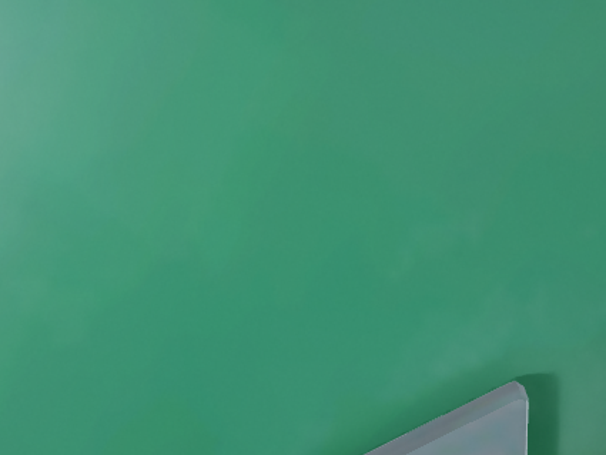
what is distance of the spot at <415, 442> to the camera
[inches] A rough figure will do. Digits only. 6
How far does the spot at <444, 435> lie from the point of view of this shot in inches? A rough figure will do. Digits only. 6
depth from camera for the spot at <456, 438>
[inches] A rough figure will do. Digits only. 6
What's the distance to the spot at <504, 441> from the camera position in inches? A rough figure will do. Digits only. 6
